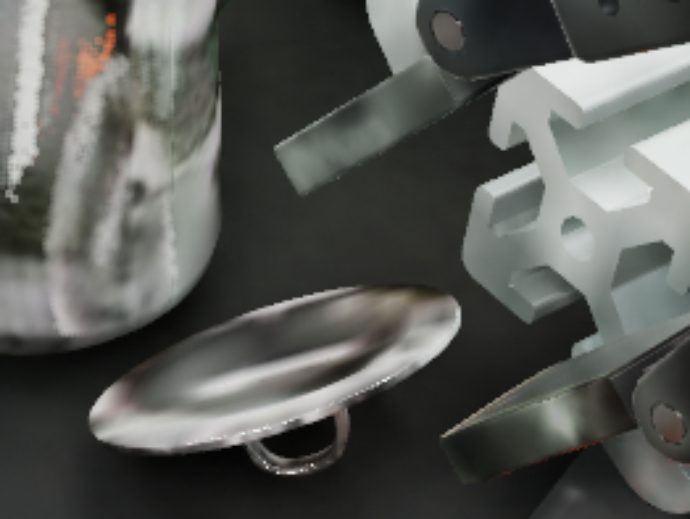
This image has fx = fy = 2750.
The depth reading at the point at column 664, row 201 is 14.4 in.
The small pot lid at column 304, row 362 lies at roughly 15.1 in from the camera.
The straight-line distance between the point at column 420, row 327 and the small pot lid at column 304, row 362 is 0.7 in.
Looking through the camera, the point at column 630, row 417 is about 12.4 in away.
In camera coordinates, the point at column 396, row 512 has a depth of 15.2 in.
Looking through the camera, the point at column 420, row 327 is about 14.7 in away.
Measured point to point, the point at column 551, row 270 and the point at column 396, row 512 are 1.7 in apart.
